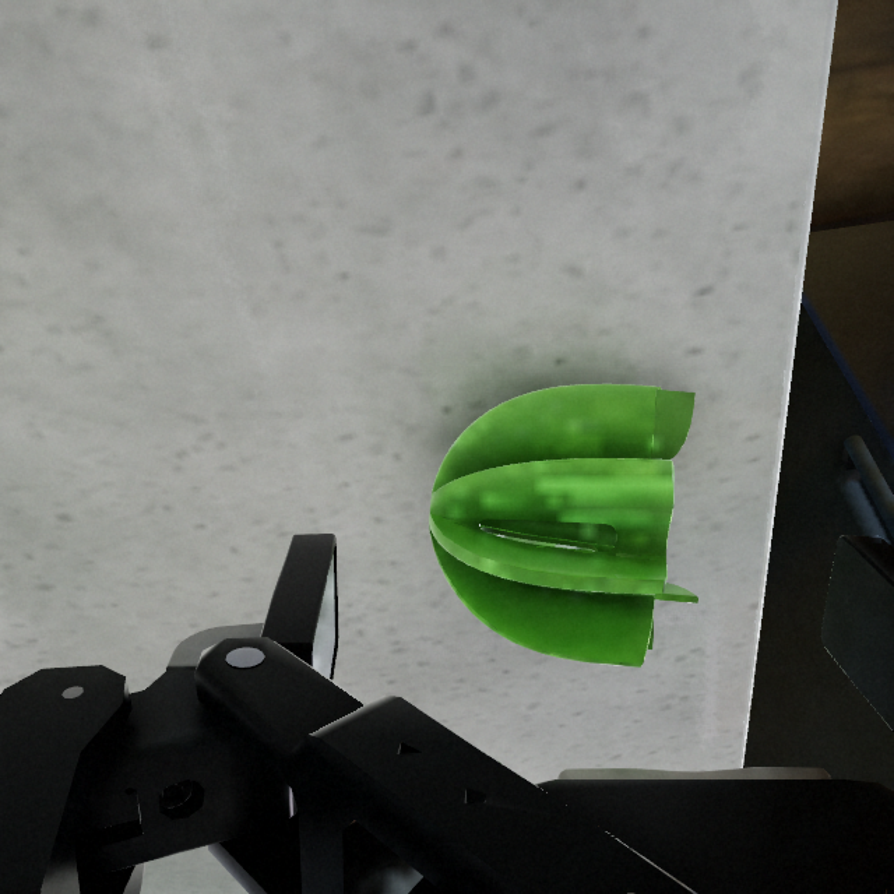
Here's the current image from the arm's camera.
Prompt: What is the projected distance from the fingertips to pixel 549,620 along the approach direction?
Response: Around 0.9 cm to go.

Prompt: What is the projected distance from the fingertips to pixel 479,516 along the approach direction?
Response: Around 1.5 cm to go.

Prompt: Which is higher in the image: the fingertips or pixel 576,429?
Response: Pixel 576,429 is higher in the image.

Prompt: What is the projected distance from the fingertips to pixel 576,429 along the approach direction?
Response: Around 1.9 cm to go.

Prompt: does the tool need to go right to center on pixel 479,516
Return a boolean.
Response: false

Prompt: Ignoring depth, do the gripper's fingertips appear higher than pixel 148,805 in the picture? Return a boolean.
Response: True.

